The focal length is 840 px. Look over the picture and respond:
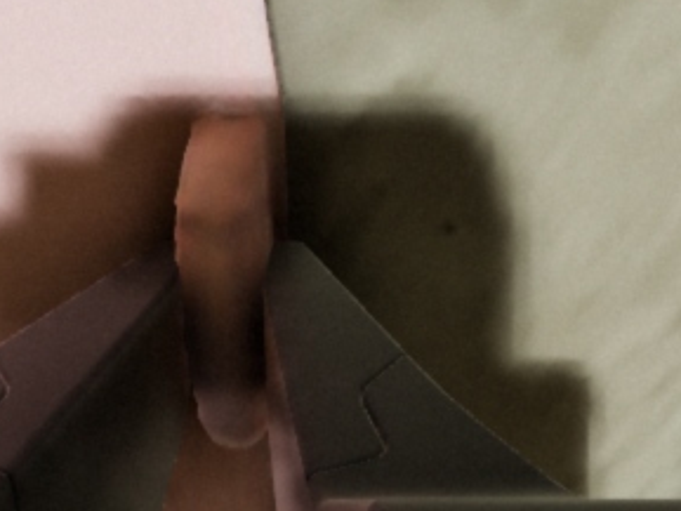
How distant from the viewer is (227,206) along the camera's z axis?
8.7cm

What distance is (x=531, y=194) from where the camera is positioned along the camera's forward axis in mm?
104

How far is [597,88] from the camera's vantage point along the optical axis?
0.098 m

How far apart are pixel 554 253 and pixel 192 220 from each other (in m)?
0.048

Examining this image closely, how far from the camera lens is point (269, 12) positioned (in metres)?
0.093

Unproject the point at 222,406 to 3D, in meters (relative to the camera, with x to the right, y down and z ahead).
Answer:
(-0.014, 0.017, 0.097)

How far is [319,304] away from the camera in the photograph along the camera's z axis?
0.081 metres

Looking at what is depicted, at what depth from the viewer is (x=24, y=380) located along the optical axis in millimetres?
65

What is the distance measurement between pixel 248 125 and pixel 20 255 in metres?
0.034

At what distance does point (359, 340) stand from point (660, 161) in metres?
0.051

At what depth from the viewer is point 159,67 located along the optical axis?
9.1 centimetres

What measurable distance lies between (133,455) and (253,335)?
0.021 metres

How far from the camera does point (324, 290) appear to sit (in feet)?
0.277

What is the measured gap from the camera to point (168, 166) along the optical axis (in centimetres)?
9.6

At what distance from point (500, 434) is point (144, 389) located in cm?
6.2

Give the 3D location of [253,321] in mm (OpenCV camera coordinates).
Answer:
(-10, 7, 92)

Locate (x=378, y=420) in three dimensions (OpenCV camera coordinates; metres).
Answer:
(0.003, 0.012, 0.060)

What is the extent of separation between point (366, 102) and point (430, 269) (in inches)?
0.96
